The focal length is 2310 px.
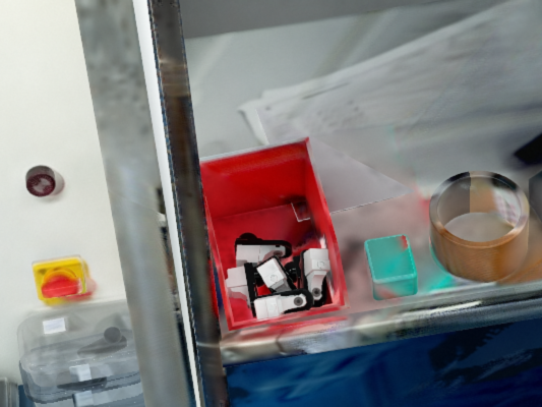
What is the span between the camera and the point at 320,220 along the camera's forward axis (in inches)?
83.51

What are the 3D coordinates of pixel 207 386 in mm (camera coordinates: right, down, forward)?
(-58, 169, 2133)

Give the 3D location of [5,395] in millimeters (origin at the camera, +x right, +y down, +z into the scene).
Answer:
(-281, 203, 2437)

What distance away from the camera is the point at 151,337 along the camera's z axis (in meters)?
1.891

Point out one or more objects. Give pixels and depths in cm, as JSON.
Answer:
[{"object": "red rotary switch", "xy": [58, 282], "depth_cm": 238.9}, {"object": "teal box", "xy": [382, 275], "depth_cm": 211.0}]

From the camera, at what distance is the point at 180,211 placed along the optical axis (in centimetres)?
202.0

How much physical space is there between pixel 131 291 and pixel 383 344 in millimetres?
665

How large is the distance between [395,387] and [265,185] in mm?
346

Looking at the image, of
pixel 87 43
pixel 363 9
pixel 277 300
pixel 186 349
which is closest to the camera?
pixel 87 43

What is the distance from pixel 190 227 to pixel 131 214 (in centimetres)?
21.6

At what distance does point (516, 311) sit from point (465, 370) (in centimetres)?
32.4

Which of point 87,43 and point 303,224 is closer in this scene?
point 87,43

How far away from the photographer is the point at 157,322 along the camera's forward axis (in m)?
1.883

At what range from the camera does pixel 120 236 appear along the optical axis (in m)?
1.829

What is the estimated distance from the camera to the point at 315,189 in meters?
2.125

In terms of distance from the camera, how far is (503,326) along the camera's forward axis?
2484mm

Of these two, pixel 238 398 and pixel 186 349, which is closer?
pixel 186 349

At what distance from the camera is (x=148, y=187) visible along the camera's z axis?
1.807m
